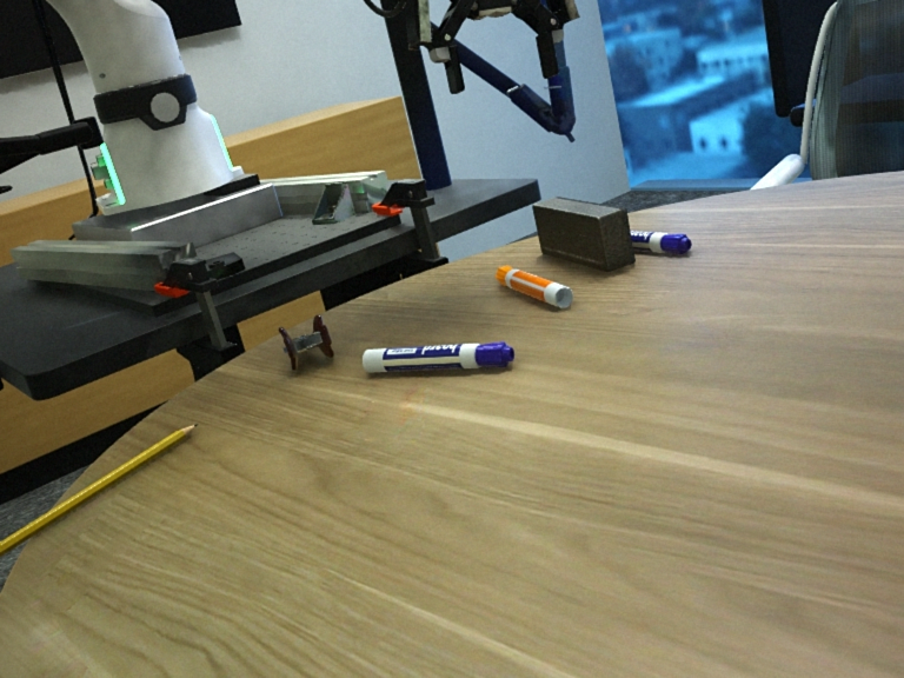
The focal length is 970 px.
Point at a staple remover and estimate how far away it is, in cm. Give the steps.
Pixel: (317, 336)
Edge pixels: (283, 350), (329, 334)
Apparent span = √((329 - 283)² + (350 - 334)²) = 49 px
Real span ≈ 3.8 cm
Depth = focal length · real span / apparent span = 970 · 3.8 / 49 = 75.2 cm
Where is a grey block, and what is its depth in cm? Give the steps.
Pixel: (611, 244)
Edge pixels: (578, 263), (589, 202)
Apparent span = √((589 - 578)² + (263 - 202)²) = 62 px
Real span ≈ 5.5 cm
Depth = focal length · real span / apparent span = 970 · 5.5 / 62 = 86.0 cm
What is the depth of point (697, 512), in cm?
45.0
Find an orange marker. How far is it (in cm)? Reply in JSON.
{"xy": [540, 286], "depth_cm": 79.5}
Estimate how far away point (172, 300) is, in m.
0.950
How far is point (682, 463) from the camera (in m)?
0.497
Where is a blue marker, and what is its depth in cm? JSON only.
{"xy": [450, 357], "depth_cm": 69.4}
